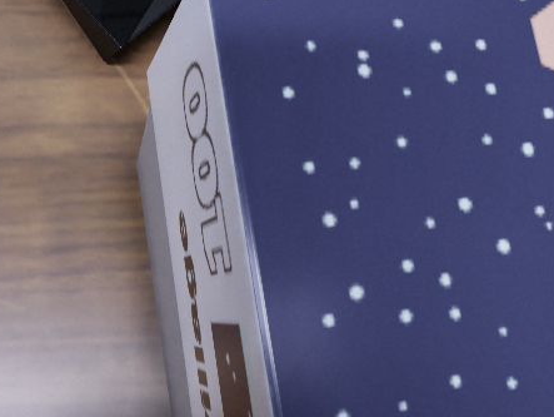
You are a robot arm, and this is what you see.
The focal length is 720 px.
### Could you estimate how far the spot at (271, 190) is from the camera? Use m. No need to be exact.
0.10 meters

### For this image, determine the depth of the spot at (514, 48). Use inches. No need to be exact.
5 inches

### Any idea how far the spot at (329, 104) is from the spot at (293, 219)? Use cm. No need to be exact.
2 centimeters

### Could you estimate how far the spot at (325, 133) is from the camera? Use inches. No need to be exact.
4 inches

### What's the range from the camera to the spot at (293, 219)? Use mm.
101 millimeters

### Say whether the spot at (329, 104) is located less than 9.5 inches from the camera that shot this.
Yes

